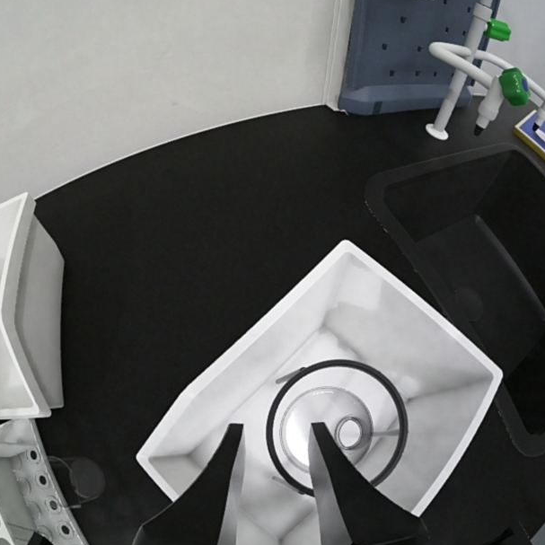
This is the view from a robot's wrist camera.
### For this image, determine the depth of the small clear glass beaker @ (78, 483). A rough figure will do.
In camera coordinates, the small clear glass beaker @ (78, 483) has a depth of 16 centimeters.

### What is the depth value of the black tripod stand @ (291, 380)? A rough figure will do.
From the lens, the black tripod stand @ (291, 380) is about 15 centimeters away.

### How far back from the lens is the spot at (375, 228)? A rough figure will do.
From the viewpoint of this photo, the spot at (375, 228) is 36 centimeters away.

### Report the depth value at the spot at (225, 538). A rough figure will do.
The depth of the spot at (225, 538) is 6 centimeters.

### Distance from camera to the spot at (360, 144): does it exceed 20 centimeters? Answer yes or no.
Yes

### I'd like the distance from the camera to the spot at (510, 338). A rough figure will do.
The spot at (510, 338) has a depth from the camera of 54 centimeters.

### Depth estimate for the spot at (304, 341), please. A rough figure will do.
The spot at (304, 341) has a depth from the camera of 28 centimeters.

